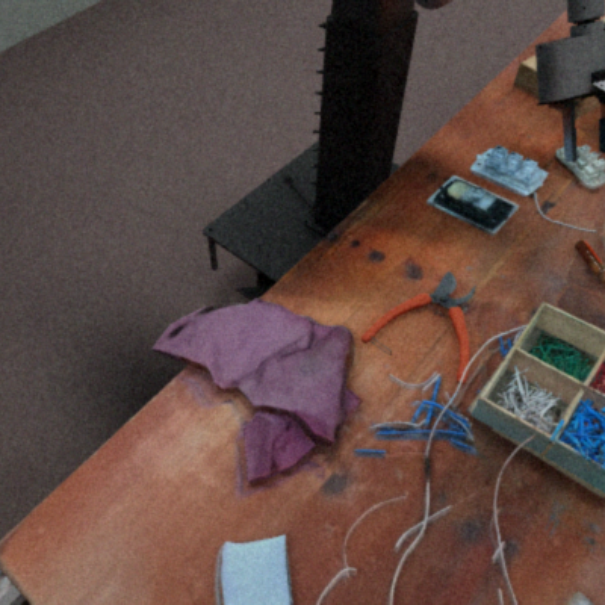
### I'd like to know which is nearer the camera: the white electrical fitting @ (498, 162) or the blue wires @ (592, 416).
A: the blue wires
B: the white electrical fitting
A

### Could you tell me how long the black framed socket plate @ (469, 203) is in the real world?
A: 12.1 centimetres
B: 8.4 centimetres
A

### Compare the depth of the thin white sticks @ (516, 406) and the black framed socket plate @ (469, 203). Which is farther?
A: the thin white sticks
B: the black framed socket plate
B

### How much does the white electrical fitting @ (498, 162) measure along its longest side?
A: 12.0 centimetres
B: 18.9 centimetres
A

